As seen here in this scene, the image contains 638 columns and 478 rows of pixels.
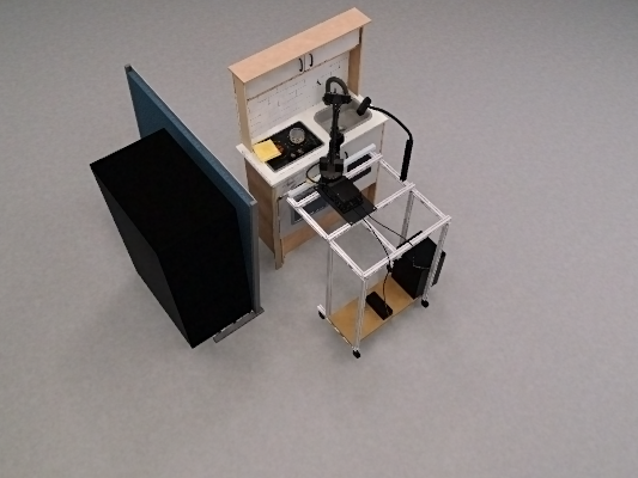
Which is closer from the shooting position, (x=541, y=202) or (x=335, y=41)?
(x=335, y=41)

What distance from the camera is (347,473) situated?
8.580 ft

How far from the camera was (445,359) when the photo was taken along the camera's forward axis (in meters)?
2.916

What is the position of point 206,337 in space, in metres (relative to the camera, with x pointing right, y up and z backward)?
(-0.532, -0.467, -2.947)

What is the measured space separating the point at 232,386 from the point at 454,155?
6.097ft

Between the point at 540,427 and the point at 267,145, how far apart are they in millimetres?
1736

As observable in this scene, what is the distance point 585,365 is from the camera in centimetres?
290.2

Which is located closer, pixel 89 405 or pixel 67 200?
pixel 89 405

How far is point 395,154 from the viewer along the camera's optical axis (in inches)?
144.04

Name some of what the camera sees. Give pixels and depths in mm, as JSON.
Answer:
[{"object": "yellow folded cloth", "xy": [261, 149], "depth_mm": 2728}]

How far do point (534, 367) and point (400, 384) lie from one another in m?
0.641

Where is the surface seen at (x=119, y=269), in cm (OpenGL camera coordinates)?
(-102.2, -15.6, -319.0)

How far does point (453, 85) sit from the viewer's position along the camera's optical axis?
13.157 ft

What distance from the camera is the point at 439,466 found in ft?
8.640

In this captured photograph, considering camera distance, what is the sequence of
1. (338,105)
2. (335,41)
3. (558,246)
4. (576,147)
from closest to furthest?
(338,105) → (335,41) → (558,246) → (576,147)

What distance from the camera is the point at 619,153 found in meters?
3.678

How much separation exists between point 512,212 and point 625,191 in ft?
2.256

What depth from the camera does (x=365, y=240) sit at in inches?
130.01
